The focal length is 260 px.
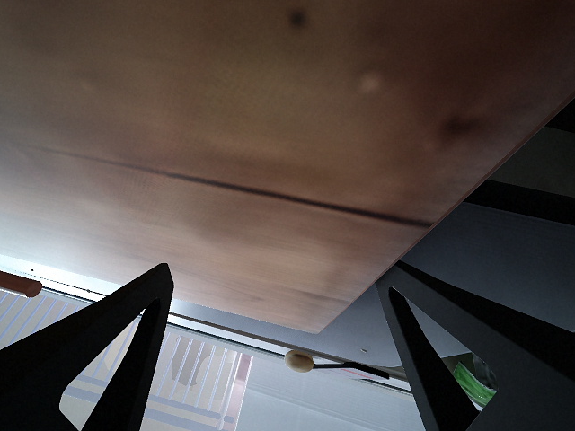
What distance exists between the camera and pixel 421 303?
0.282 ft

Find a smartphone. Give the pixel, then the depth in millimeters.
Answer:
(358, 369), 426 millimeters

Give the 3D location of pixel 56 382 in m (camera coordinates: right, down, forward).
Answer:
(-0.050, 0.036, 0.053)

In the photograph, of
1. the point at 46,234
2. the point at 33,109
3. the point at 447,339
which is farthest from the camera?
the point at 447,339

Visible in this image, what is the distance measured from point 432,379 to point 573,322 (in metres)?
0.150

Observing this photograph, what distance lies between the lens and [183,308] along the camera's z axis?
1.230 feet

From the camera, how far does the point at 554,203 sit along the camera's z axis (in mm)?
112

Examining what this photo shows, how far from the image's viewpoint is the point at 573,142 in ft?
2.195

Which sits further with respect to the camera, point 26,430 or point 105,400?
point 105,400

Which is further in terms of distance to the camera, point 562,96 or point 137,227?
point 137,227

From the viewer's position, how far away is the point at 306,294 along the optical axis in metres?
0.143

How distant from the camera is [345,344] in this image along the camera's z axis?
0.341m

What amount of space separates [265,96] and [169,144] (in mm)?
30

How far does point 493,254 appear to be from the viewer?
0.433ft

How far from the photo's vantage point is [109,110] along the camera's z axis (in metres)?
0.059

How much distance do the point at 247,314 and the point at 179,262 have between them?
0.340 ft

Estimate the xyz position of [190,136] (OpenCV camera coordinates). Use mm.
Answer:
(-23, -19, 60)

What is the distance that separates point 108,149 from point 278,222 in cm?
5.4
